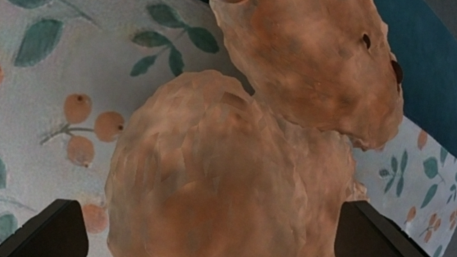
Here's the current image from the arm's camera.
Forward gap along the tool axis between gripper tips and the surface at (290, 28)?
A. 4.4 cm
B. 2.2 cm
A
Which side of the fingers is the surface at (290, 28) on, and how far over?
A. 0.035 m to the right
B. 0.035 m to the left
A
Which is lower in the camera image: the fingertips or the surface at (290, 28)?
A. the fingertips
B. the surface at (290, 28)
A
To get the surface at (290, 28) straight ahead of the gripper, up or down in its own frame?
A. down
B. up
B
